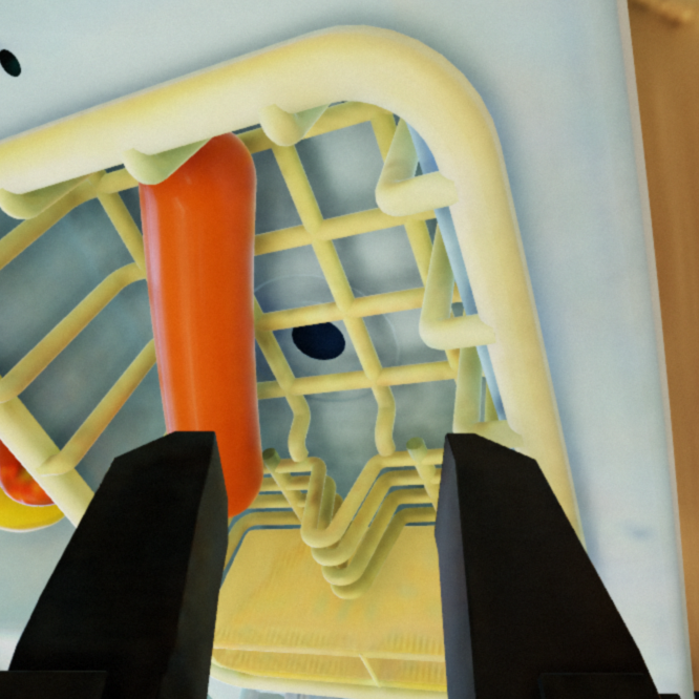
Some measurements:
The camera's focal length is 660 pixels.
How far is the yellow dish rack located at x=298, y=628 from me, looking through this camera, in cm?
19.8 cm

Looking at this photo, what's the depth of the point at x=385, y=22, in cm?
9.0 cm

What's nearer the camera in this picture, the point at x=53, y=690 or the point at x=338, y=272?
the point at x=53, y=690

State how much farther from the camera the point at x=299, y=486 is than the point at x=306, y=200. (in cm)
5.0 cm

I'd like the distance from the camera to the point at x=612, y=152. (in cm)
9.4 cm

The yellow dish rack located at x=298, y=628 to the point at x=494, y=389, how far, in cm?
11.4 cm

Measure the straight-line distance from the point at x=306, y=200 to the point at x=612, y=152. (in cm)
8.1 cm

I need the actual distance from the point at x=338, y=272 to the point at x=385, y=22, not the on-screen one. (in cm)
8.4 cm

